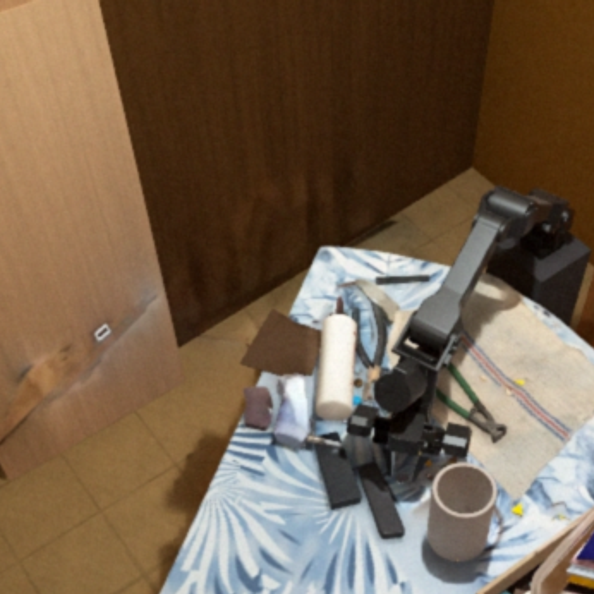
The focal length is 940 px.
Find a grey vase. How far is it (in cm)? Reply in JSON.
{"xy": [460, 486], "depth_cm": 137.7}
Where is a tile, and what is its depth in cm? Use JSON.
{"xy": [570, 570], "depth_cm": 127.3}
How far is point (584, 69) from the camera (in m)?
2.493
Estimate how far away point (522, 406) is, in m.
1.577
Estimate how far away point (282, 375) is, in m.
1.581
